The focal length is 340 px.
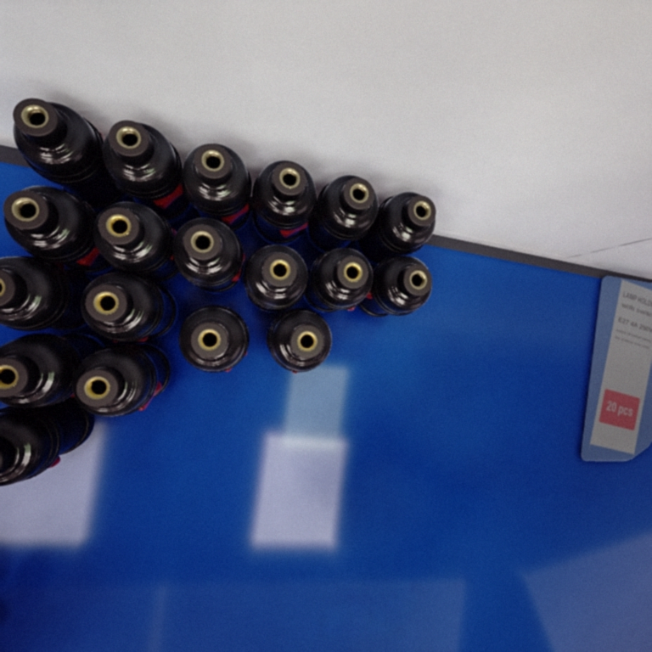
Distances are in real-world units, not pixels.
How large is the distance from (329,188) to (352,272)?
5.6 cm

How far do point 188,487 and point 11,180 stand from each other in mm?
241

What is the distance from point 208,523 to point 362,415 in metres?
0.139

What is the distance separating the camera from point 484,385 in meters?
0.302

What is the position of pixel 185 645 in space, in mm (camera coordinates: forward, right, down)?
(247, -101, 230)

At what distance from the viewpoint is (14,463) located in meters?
0.172

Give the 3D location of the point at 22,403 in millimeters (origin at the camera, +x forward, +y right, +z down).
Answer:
(175, -155, 40)

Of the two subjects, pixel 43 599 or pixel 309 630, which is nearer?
pixel 43 599

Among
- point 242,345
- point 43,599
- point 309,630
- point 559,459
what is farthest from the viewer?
point 559,459

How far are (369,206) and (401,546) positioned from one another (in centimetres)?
26.8

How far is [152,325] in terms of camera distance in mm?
198

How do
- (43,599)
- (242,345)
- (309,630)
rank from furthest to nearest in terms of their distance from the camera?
(309,630)
(43,599)
(242,345)

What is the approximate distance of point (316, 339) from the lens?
196mm

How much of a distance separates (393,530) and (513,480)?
11.9 cm

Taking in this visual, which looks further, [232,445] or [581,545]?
[581,545]

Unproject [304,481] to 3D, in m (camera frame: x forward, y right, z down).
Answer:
(0.267, -0.017, 0.121)

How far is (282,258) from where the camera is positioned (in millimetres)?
192

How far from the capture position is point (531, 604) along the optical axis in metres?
0.309

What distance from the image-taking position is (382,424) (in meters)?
0.281

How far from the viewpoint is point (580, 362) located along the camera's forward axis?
1.064 ft

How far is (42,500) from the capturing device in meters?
0.229

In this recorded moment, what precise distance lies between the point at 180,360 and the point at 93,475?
0.096m
